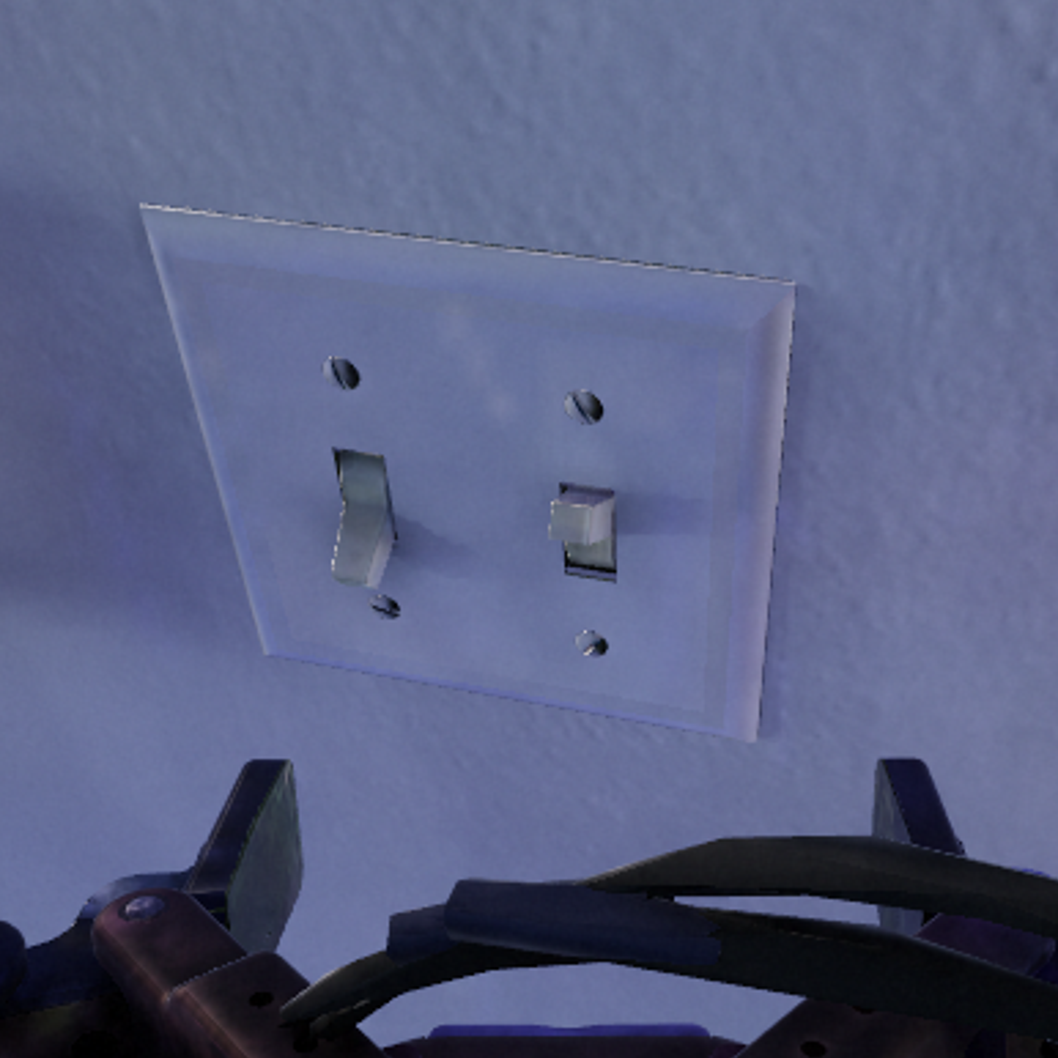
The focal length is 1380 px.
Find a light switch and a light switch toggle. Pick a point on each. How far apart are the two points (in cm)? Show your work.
Light switch: at (297, 385), depth ≈ 25.7 cm
Light switch toggle: at (371, 500), depth ≈ 27.3 cm
Gap in the image plane ≈ 2.3 cm
Depth gap = 27.3 − 25.7 = 1.6 cm
Total distance = √(gap in the image plane² + depth gap²) = √(2.3² + 1.6²) = 2.8 cm
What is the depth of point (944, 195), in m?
0.207
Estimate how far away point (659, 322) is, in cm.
22.8
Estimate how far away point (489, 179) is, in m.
0.224
